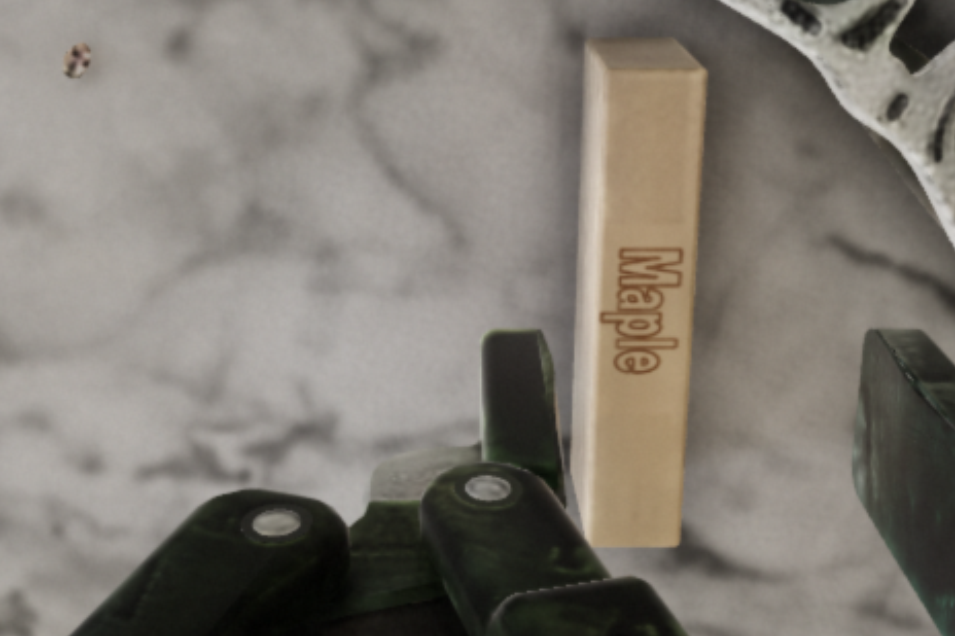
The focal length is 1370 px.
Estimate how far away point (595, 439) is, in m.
0.206
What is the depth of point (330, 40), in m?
0.214
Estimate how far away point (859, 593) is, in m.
0.243
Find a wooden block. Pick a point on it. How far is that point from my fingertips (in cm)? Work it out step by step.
Where the fingertips would meet: pixel (688, 395), depth ≈ 16.8 cm
Wooden block: pixel (661, 124), depth ≈ 19.2 cm
Forward = object depth - fingertip depth = 19.2 - 16.8 = 2.4 cm
Right of the fingertips ≈ 0.1 cm
Down from the fingertips ≈ -3.4 cm
Total distance = √(forward² + right² + down²) = √(2.4² + 0.1² + (-3.4)²) = 4.2 cm
